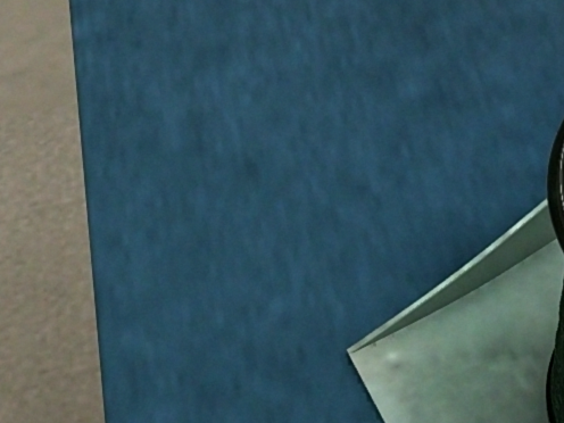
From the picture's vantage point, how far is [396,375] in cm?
39.2

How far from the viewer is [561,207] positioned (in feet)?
0.981

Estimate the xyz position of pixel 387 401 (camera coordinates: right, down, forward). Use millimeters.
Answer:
(29, 53, 387)

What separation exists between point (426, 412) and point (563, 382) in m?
0.047

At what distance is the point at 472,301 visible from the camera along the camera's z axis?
402 mm

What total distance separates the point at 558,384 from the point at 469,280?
0.165 feet

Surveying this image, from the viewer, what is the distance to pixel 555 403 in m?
0.366

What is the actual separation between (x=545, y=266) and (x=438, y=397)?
52mm

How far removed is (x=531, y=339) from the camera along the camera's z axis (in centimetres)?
39.2

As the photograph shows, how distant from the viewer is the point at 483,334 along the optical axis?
0.395 m

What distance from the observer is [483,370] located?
388 millimetres

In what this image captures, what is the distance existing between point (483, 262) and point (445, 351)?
0.091 feet

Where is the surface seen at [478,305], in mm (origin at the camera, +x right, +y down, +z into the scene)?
(57, 27, 401)

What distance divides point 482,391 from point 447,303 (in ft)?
0.099

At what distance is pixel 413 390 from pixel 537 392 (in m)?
0.034

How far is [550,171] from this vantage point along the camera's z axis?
306mm

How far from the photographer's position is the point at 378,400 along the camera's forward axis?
1.273 ft

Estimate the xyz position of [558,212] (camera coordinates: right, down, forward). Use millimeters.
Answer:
(59, 0, 299)
